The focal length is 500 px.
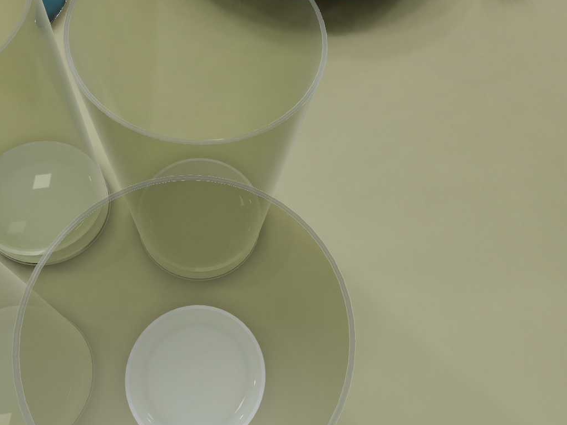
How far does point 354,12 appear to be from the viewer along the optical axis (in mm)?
343

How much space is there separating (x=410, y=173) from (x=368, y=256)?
60mm

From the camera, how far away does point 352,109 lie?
0.31 meters

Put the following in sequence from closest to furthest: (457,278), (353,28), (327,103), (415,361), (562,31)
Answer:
(415,361), (457,278), (327,103), (353,28), (562,31)

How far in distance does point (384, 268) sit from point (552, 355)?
0.10 meters

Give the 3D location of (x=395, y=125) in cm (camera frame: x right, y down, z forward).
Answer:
(7.0, -5.4, 31.1)

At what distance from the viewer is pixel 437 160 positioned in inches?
12.06

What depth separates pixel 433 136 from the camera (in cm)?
31.3

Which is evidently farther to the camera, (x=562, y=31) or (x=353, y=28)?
(x=562, y=31)

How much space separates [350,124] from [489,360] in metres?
0.15

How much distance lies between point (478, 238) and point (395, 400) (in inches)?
4.12

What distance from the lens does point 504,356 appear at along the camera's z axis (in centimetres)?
26.6

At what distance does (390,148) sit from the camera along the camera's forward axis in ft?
1.00

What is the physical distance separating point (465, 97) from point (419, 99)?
31 mm

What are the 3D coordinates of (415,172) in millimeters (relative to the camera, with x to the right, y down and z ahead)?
(79, -24, 301)

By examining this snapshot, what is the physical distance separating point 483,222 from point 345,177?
84mm

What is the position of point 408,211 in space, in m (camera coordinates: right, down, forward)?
(0.072, -0.001, 0.290)

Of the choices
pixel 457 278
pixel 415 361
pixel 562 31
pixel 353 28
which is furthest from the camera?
pixel 562 31

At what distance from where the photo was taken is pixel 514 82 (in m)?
0.34

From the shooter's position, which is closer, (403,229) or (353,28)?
(403,229)

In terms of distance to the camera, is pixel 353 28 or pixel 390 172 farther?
pixel 353 28

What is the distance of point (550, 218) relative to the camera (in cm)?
30.2

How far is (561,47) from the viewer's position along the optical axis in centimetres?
35.8
